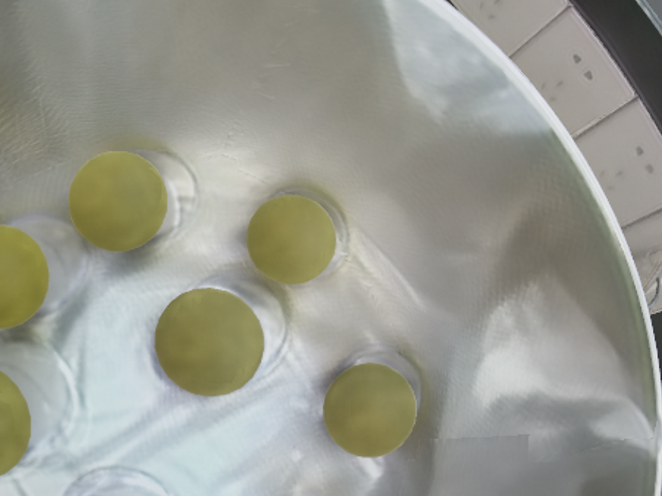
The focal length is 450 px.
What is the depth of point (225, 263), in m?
0.174
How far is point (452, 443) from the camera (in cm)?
15.1
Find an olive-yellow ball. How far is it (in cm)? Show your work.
Location: (292, 234)
Opposite edges: (246, 239), (336, 239)
Span in the image = 336 - 246 = 90 px
Real span: about 3.2 cm
Distance from the camera = focal length * real span / span in the image = 450 * 3.2 / 90 = 16.0 cm
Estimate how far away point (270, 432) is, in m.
0.156
